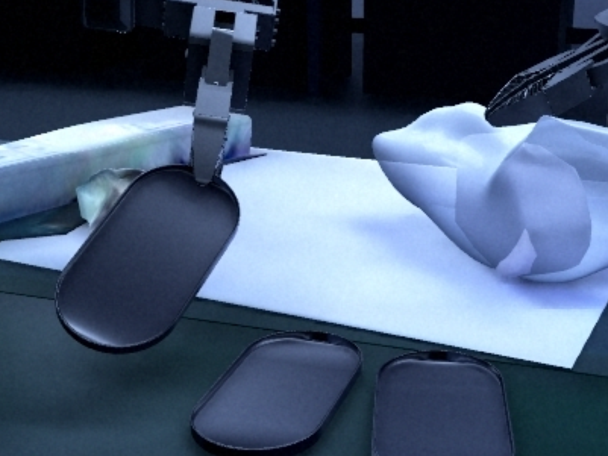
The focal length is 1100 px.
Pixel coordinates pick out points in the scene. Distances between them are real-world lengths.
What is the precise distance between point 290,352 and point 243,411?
0.095 m

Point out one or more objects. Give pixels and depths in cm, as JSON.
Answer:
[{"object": "translucent bag", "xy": [457, 178], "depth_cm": 96.4}]

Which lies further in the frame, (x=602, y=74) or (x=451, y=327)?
(x=602, y=74)

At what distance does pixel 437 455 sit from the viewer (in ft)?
2.284

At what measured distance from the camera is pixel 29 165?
3.668 ft

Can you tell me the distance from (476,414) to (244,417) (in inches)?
6.17

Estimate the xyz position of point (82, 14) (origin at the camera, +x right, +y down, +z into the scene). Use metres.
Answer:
(-0.193, -0.187, 0.969)

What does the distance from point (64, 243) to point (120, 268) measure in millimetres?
282

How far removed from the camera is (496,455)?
695 mm

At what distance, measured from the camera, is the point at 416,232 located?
108.0cm

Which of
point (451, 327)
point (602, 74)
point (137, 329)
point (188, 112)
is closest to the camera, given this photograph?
point (137, 329)

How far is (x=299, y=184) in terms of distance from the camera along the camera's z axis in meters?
1.229

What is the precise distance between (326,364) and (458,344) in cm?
10.7

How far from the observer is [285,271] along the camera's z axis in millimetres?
988

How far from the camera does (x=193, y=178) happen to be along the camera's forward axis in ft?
2.828

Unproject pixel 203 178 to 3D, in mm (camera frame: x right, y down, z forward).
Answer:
(-77, -38, 847)

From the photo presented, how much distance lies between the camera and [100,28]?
38.60 inches

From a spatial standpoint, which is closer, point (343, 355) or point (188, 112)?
point (343, 355)
